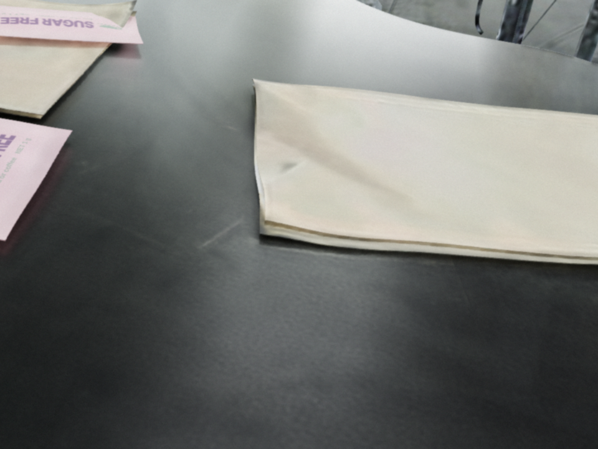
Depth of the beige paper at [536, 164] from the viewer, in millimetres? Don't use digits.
two hundred ninety-seven millimetres

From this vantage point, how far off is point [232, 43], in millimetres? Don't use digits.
three hundred sixty-six millimetres

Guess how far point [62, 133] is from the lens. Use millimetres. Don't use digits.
two hundred sixty-seven millimetres

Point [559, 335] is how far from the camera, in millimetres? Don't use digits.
two hundred eighteen millimetres

